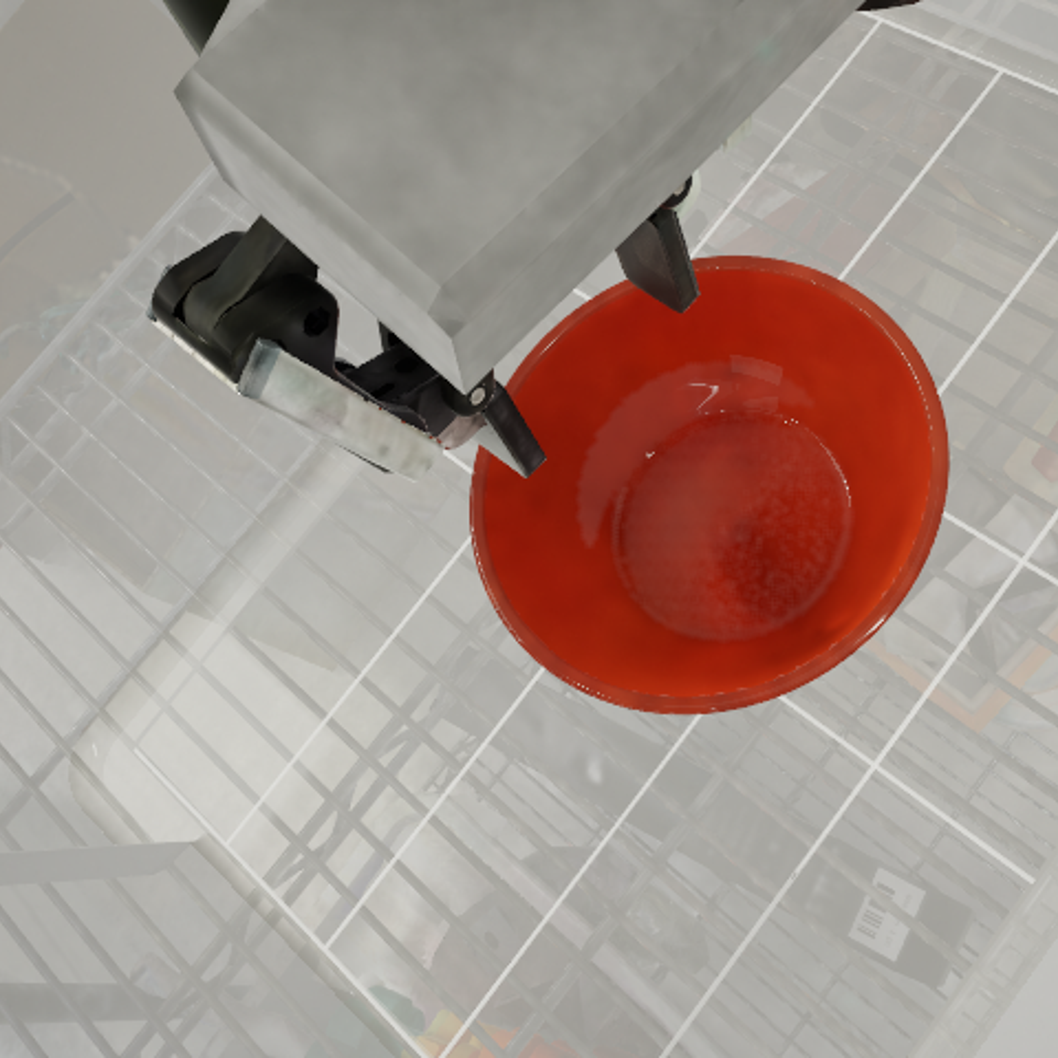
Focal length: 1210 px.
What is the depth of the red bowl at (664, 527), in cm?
40.2
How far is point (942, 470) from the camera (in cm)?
36.8
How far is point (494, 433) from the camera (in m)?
0.286
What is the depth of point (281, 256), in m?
0.215
